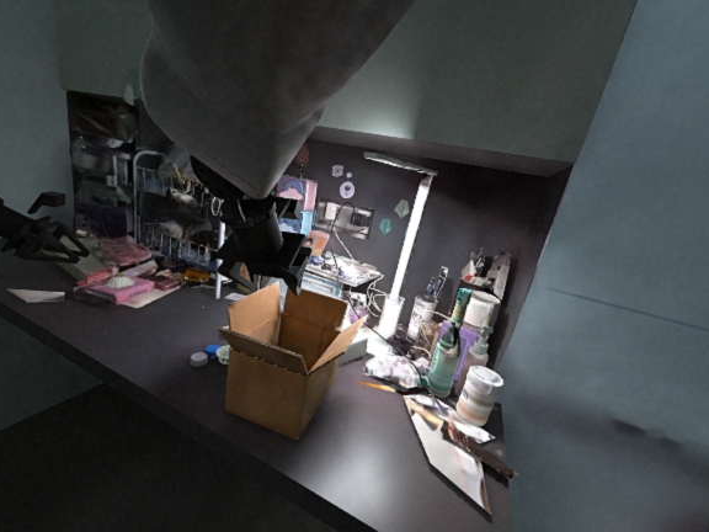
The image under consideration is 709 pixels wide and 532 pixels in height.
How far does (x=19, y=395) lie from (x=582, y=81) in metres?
1.985

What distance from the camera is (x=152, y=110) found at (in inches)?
7.48

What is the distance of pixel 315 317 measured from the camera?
1.893ft

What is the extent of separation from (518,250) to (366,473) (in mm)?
642

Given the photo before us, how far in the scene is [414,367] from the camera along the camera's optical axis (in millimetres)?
641

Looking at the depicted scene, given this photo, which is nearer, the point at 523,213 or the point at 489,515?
the point at 489,515

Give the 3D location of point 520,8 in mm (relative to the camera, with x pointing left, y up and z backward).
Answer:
(-286, 441, -479)

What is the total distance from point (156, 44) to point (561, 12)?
621 mm

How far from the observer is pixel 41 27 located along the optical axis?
0.963 m

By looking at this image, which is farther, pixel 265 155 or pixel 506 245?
pixel 506 245

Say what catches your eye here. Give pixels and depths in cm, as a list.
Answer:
- pink small carton [99, 293]: 72.0 cm
- green bottle [441, 368]: 59.2 cm
- dark brown flat strip [465, 439]: 49.0 cm
- crumpled white wrappers [394, 367]: 64.5 cm
- brown cardboard box [284, 344]: 61.7 cm

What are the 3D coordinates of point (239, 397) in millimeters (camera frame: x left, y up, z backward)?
(184, -213, -475)

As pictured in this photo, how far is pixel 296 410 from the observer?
1.459 feet

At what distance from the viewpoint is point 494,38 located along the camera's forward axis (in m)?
0.502

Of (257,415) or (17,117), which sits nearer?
(257,415)

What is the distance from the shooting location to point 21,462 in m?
1.057

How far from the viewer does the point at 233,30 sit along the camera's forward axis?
9.4 centimetres

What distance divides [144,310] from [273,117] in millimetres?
782
